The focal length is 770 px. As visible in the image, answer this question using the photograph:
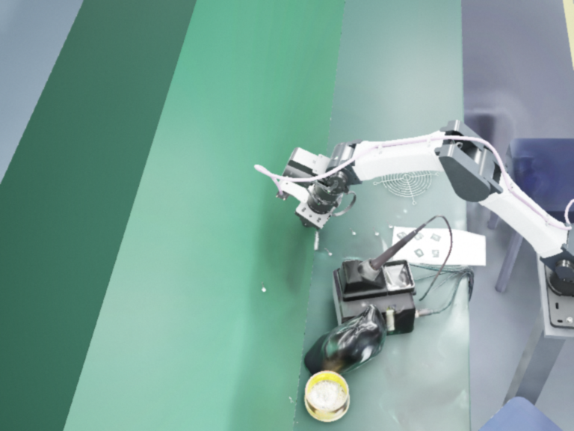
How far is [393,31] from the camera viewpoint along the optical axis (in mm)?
2126

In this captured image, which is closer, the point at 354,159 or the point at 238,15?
the point at 354,159

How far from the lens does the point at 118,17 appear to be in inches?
87.66

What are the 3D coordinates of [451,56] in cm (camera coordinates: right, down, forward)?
(43.6, -42.3, 205.2)

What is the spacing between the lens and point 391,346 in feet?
5.039

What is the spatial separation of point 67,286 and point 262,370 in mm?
473

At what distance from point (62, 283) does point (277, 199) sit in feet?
1.680

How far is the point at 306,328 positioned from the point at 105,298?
0.434 m

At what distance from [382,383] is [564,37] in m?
2.220

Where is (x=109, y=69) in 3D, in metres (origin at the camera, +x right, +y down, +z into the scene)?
(-0.481, -0.396, 2.090)

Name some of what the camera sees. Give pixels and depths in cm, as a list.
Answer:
- yellow round container (328, 376): 147.1 cm
- black soldering iron stand (383, 280): 149.6 cm
- black plastic bag (362, 335): 143.5 cm

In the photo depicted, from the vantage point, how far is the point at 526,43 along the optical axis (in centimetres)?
317.5

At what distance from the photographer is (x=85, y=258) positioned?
1.706 m

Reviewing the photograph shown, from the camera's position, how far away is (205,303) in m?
1.619

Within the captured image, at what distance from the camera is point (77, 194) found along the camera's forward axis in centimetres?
182.1

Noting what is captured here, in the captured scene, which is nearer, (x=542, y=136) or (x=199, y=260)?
(x=199, y=260)

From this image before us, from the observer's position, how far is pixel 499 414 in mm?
1770

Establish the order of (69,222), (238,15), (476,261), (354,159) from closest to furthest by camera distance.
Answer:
(354,159), (476,261), (69,222), (238,15)
